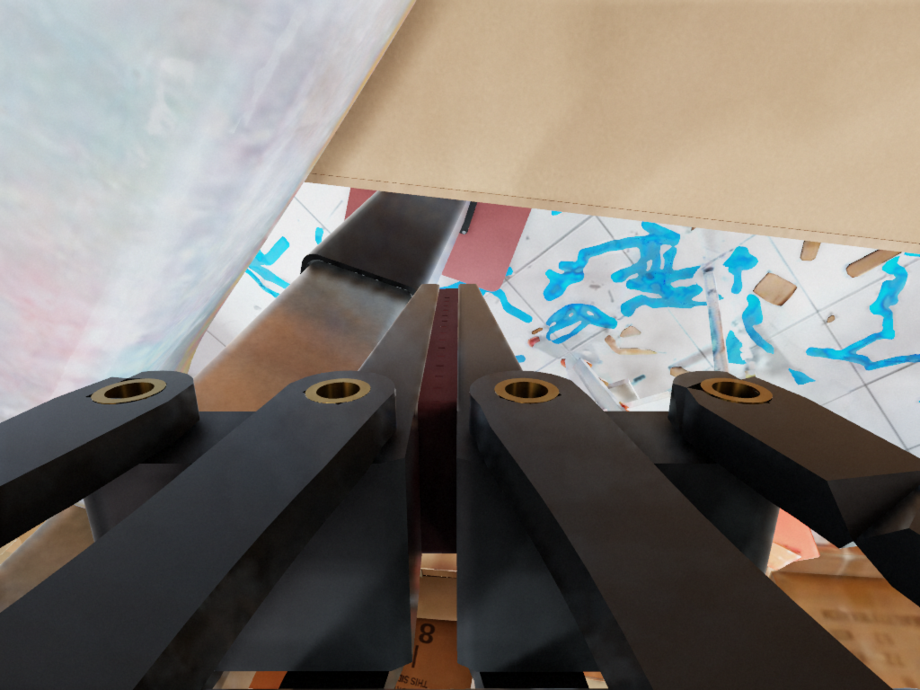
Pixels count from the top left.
How much farther forward along the tool axis is the spot at pixel [687, 187] than the fingertips?
[1] 3 centimetres [2] 4 centimetres
[2]
In gripper-forward terms, how far away is the spot at pixel [473, 28] from the tips?
[1] 4 centimetres [2] 8 centimetres
[1]
For alignment with the spot at pixel [843, 84], would you move the gripper left or right?
[1] left [2] right
[2]
Seen from my wrist camera, is the spot at pixel [843, 84] above or below my line, and how far?
[1] down 6 centimetres [2] up 6 centimetres
[2]
Identify whether the spot at pixel [687, 187] is left or right of the gripper in the image.
[1] right [2] left
[1]
what's the forward distance to the spot at pixel [843, 84] from the fingertips along the tool axis
[1] 3 centimetres [2] 14 centimetres [3] 8 centimetres [4] 5 centimetres
[1]
